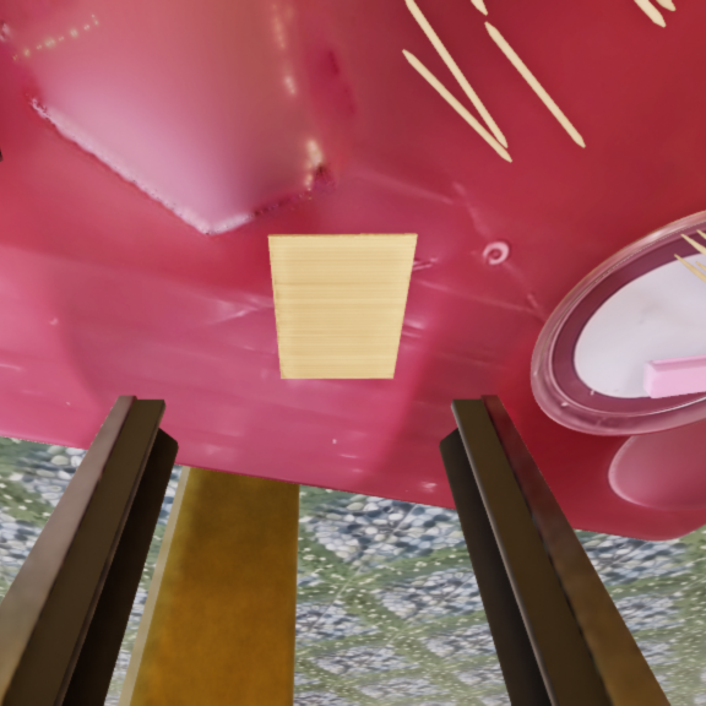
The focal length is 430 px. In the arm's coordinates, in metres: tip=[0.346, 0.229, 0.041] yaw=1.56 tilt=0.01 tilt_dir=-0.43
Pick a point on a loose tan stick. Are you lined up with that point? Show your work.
Loose tan stick: at (494, 30)
Going straight down, the gripper lands at: (310, 253)
Offset right in the image ≈ 0.061 m
Offset up in the image ≈ 0.082 m
Image right, in the arm's axes = (cos(yaw), sin(yaw)) = (cos(1.56), sin(1.56)) = (0.011, 1.000)
Image up, in the arm's axes = (-sin(yaw), cos(yaw)) = (-1.000, 0.011)
Move = offset right × image right + offset up × image up = 0.061 × (0.011, 1.000) + 0.082 × (-1.000, 0.011) = (-0.081, 0.062) m
New position = tip + move = (0.346, 0.229) + (-0.081, 0.062) = (0.265, 0.291) m
Length of the move = √((-0.081)² + 0.062²) = 0.102 m
Lined up (within 0.02 m)? 0.102 ≥ 0.02, so no
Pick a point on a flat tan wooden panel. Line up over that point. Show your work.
Flat tan wooden panel: at (320, 322)
Going straight down, the gripper lands at: (310, 253)
Offset right in the image ≈ 0.005 m
Offset up in the image ≈ -0.039 m
Image right, in the arm's axes = (cos(yaw), sin(yaw)) = (cos(1.56), sin(1.56)) = (0.011, 1.000)
Image up, in the arm's axes = (-sin(yaw), cos(yaw)) = (-1.000, 0.011)
Move = offset right × image right + offset up × image up = 0.005 × (0.011, 1.000) + (-0.039) × (-1.000, 0.011) = (0.039, 0.005) m
New position = tip + move = (0.346, 0.229) + (0.039, 0.005) = (0.385, 0.234) m
Length of the move = √(0.039² + 0.005²) = 0.039 m
Lined up already (within 0.02 m)? 0.039 ≥ 0.02, so no
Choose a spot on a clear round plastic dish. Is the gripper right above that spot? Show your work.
Clear round plastic dish: at (630, 331)
Going straight down, the gripper lands at: (310, 253)
Offset right in the image ≈ 0.165 m
Offset up in the image ≈ -0.044 m
Image right, in the arm's axes = (cos(yaw), sin(yaw)) = (cos(1.56), sin(1.56)) = (0.011, 1.000)
Image up, in the arm's axes = (-sin(yaw), cos(yaw)) = (-1.000, 0.011)
Move = offset right × image right + offset up × image up = 0.165 × (0.011, 1.000) + (-0.044) × (-1.000, 0.011) = (0.046, 0.165) m
New position = tip + move = (0.346, 0.229) + (0.046, 0.165) = (0.392, 0.394) m
Length of the move = √(0.046² + 0.165²) = 0.171 m
Lined up (within 0.02 m)? 0.171 ≥ 0.02, so no
